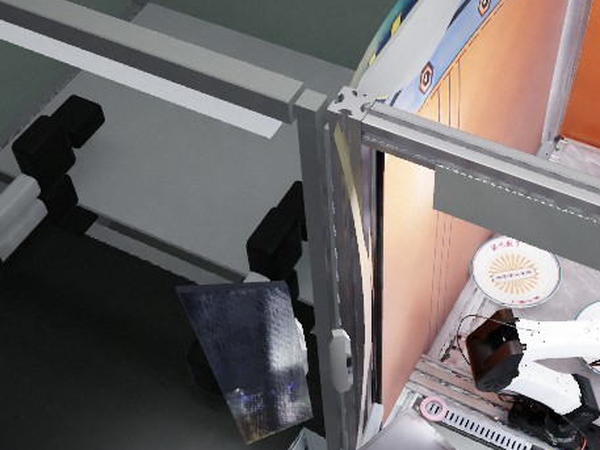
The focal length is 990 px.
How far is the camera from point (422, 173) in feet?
5.178

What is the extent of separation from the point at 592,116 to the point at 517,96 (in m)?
0.504

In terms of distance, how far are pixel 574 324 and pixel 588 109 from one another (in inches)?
34.55

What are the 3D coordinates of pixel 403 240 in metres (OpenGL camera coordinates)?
(0.169, -0.026, -1.598)

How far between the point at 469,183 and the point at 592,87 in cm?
131.1

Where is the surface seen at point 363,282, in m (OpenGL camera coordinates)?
(0.088, -0.080, -1.364)

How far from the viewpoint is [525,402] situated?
1963mm

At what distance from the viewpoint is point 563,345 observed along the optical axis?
1.636m

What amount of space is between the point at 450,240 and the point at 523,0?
0.487 m

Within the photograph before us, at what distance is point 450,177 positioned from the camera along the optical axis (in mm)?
1145

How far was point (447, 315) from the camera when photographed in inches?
85.14

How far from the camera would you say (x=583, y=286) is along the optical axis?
2155mm

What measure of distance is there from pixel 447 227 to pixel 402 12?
2.035 ft

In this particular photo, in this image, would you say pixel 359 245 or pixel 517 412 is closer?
pixel 359 245

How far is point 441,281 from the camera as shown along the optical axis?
199.8cm

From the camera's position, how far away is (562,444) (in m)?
1.901

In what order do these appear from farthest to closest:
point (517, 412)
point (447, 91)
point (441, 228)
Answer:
point (517, 412) > point (441, 228) > point (447, 91)

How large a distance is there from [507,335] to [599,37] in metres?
0.886

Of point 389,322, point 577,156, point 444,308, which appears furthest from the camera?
point 577,156

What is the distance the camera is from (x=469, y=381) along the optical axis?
6.690ft

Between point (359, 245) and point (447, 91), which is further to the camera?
point (447, 91)

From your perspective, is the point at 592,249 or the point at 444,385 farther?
the point at 444,385

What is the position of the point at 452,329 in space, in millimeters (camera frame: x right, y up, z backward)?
(336, -231, -2164)
